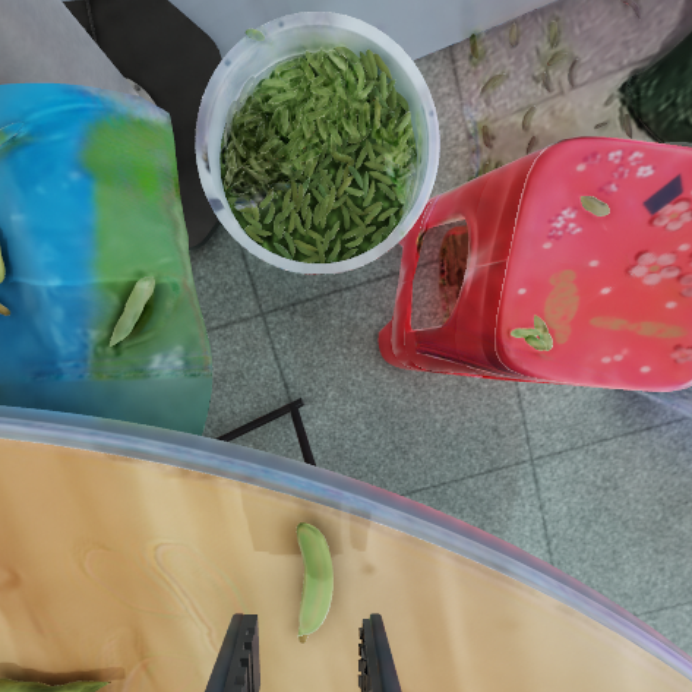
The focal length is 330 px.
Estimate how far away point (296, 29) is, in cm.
53.2
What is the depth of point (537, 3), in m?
0.720
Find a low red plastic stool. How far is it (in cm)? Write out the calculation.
Position in the image: (663, 240)
Edge pixels: (560, 384), (588, 136)
Span in the image = √((588 - 560)² + (384 - 136)²) = 250 px
Physical span ≈ 27.9 cm
Distance = focal length × physical span / span in the image = 330 × 27.9 / 250 = 36.8 cm
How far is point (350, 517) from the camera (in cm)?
12.4
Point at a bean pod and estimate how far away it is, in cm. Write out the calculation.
Position in the image: (316, 558)
Edge pixels: (314, 526), (316, 630)
Span in the image = √((316 - 314)² + (630 - 526)²) = 104 px
Physical span ≈ 3.9 cm
Distance = focal length × physical span / span in the image = 330 × 3.9 / 104 = 12.4 cm
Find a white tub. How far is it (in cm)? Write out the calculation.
Position in the image: (290, 27)
Edge pixels: (227, 52), (407, 232)
Span in the image = √((407 - 227)² + (232 - 52)²) = 255 px
Physical span ≈ 40.8 cm
Distance = focal length × physical span / span in the image = 330 × 40.8 / 255 = 52.8 cm
